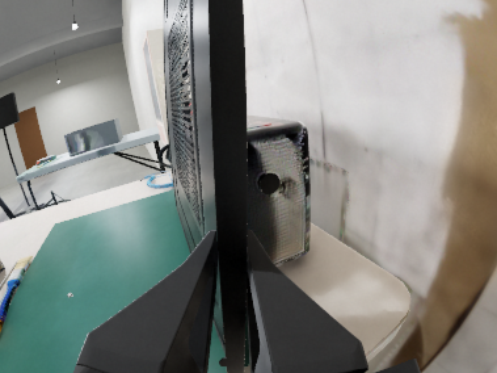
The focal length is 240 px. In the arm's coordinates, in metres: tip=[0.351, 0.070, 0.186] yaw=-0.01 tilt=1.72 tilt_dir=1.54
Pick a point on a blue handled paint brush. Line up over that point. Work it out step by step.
Blue handled paint brush: at (21, 263)
Where the gripper would land: (254, 350)
Error right in the picture ≈ -0.363 m
Error up in the picture ≈ 0.092 m
Picture right, in the arm's axes = (cos(yaw), sin(yaw)) = (cos(-0.01), sin(-0.01)) = (1.000, -0.010)
Picture up, in the arm's axes = (-sin(yaw), cos(yaw)) = (0.010, 1.000)
Move = error right * picture right + error up * picture up = -0.363 * (1.000, -0.010) + 0.092 * (0.010, 1.000) = (-0.362, 0.096) m
New position = tip + move = (0.351, 0.070) + (-0.362, 0.096) = (-0.011, 0.166) m
Distance to move = sqrt((-0.362)^2 + 0.096^2) = 0.375 m
Lined up before moving (within 0.02 m)? 0.375 >= 0.02, so no
